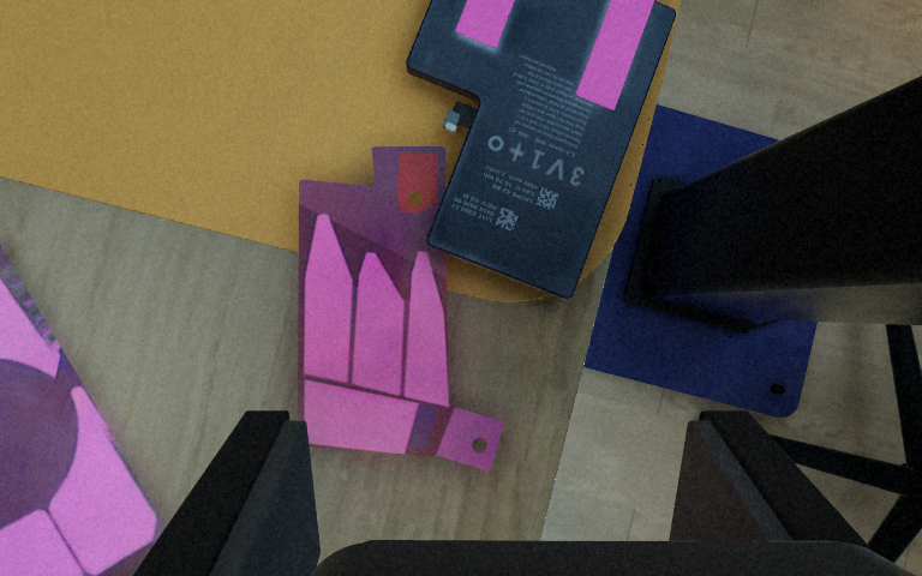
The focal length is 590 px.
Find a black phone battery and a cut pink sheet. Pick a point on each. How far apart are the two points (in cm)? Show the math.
Black phone battery: at (580, 109), depth: about 16.2 cm
Cut pink sheet: at (346, 309), depth: about 16.0 cm
Gap in the image plane: about 8.5 cm
Depth gap = 16.2 - 16.0 = 0.2 cm
Straight-line distance = sqrt(gap in the image plane^2 + depth gap^2) = sqrt(8.5^2 + 0.2^2) = 8.5 cm
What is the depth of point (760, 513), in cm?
7.1
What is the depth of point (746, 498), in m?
0.074
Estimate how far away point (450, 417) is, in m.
0.161
